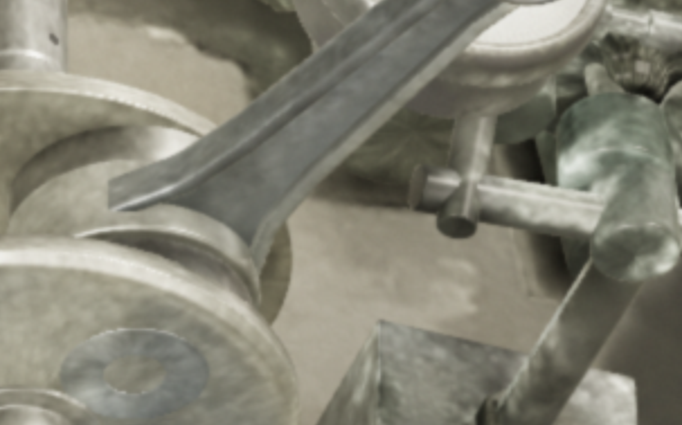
Q1. How much greater is the camera distance to the point at (291,59) than to the grey steel crankshaft seen at (30,351), in cm?
A1. 37.1

Q2. Distance of the point at (118,414) from the lens, in cm?
A2. 79.4

Q3. If I'm looking through this camera, how far away is the point at (111,354), in cm?
A3. 78.1

